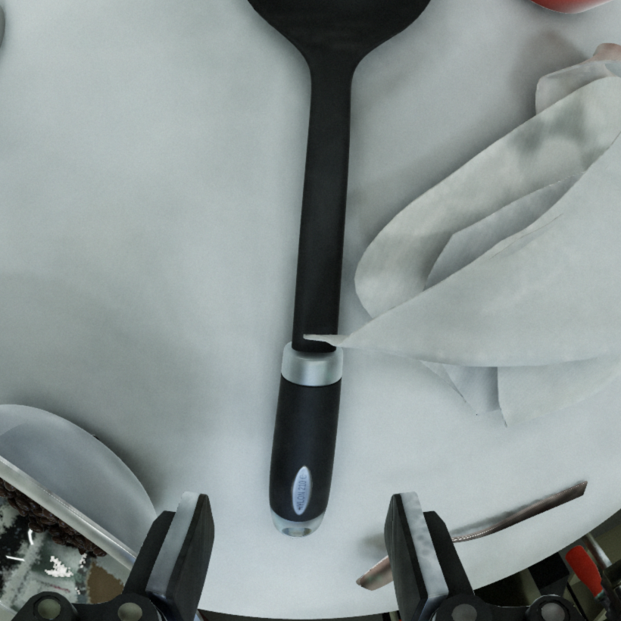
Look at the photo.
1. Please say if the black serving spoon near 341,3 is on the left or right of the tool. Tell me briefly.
Right, that's it.
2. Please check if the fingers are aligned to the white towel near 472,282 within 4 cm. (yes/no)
no
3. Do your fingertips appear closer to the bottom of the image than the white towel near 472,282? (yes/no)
Yes.
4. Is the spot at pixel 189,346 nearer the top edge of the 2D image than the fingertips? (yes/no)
Yes.
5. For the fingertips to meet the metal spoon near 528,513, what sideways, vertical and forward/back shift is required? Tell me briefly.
15.1 cm right, 11.0 cm down and 6.8 cm forward.
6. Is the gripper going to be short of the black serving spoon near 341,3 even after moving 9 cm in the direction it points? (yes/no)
no
